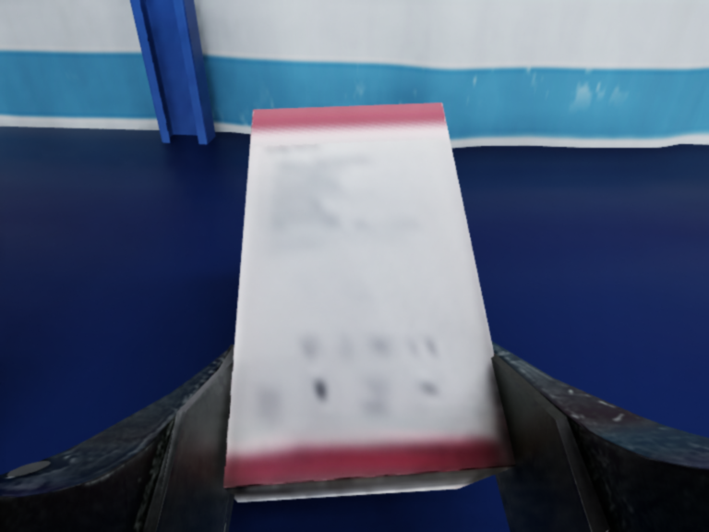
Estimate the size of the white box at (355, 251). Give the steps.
Physical size ≈ 12.4 cm
Endpoints: (346, 106), (370, 494)
Size in the image = sqrt((370 - 346)^2 + (494 - 106)^2) = 389 px
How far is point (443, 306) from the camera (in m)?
0.132
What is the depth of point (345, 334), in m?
0.128
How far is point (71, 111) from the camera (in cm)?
48.8
